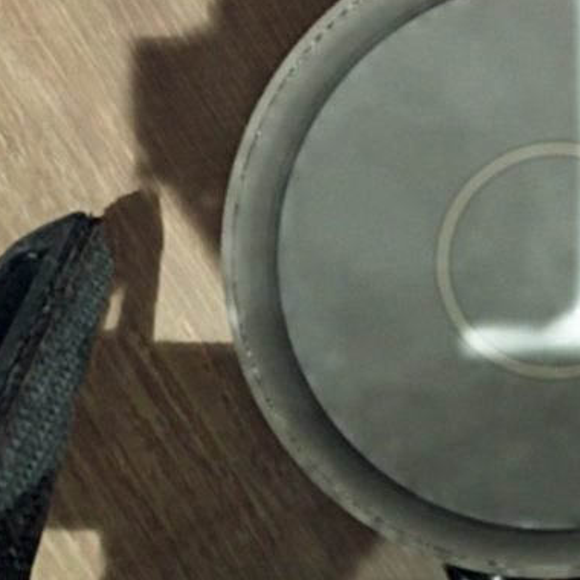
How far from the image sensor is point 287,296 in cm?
11.3

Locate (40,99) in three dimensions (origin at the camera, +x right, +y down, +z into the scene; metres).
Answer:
(-0.043, -0.033, 0.177)

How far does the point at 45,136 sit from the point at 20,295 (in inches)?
2.63

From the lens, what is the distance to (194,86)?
17.3 centimetres

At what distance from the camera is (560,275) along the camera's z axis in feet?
0.34

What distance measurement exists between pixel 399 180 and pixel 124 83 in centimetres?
8.2

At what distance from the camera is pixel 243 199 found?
0.387ft

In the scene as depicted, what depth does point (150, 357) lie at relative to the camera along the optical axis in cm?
17.7

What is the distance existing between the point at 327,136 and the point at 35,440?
0.149 feet

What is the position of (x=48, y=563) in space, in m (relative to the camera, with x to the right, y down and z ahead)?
(-0.044, 0.050, 0.182)

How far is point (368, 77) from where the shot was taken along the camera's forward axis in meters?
0.11

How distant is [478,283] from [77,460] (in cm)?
10.0

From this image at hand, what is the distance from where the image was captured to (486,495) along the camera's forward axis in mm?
110

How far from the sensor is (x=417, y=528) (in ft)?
0.38

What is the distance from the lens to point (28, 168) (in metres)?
0.18

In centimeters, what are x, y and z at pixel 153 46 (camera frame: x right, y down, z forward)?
(-2.3, -4.2, 17.4)
